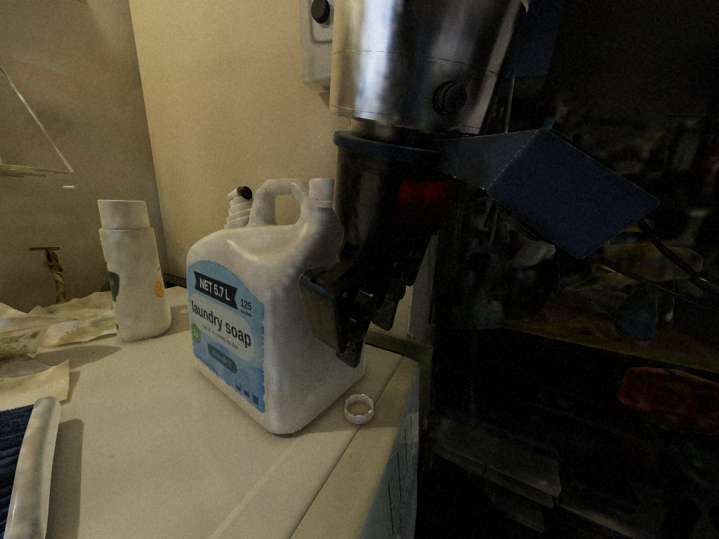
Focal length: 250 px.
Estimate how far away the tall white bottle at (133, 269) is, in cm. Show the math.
Actual span ≈ 17.9 cm
Opposite edges: (127, 230), (146, 338)
Span in the image = √((146 - 127)² + (338 - 230)²) = 110 px
Depth = focal length · actual span / span in the image = 250 · 17.9 / 110 = 40.7 cm
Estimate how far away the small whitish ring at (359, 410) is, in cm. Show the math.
Actual span ≈ 3.4 cm
Opposite edges: (358, 393), (358, 423)
Span in the image = 423 - 393 = 30 px
Depth = focal length · actual span / span in the image = 250 · 3.4 / 30 = 28.3 cm
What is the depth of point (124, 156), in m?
0.775
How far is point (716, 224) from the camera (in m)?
0.894
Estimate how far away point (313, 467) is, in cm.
22.5
